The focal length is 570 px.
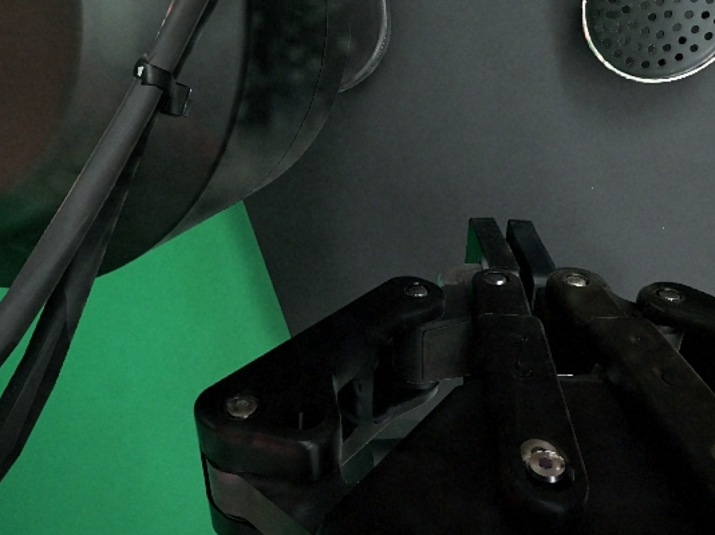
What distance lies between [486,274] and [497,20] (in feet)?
0.970

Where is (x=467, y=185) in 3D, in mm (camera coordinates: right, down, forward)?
(81, -60, 410)

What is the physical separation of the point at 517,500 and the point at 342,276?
15.40 inches

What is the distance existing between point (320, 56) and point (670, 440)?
14.0 cm

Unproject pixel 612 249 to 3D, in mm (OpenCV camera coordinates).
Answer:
(185, -13, 402)

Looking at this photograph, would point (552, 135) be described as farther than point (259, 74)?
Yes

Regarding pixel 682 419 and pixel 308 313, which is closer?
pixel 682 419

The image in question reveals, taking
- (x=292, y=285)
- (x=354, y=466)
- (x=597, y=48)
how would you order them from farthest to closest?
(x=292, y=285)
(x=597, y=48)
(x=354, y=466)

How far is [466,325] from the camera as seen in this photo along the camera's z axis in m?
0.121

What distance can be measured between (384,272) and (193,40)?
355 millimetres

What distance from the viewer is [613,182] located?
1.266 ft

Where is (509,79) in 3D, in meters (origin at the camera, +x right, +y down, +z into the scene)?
(0.104, -0.128, 0.378)

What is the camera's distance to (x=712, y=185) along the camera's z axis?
1.219 ft

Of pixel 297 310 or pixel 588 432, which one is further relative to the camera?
pixel 297 310

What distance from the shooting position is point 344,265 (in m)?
0.455

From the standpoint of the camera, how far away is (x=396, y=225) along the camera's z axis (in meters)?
0.433

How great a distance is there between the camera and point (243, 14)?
117mm

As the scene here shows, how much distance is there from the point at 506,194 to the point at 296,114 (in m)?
0.268

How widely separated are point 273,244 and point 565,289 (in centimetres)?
36.1

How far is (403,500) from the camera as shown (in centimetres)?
7.5

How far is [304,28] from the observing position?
0.496ft

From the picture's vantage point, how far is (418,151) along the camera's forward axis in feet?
1.343

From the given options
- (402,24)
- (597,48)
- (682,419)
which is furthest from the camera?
(402,24)
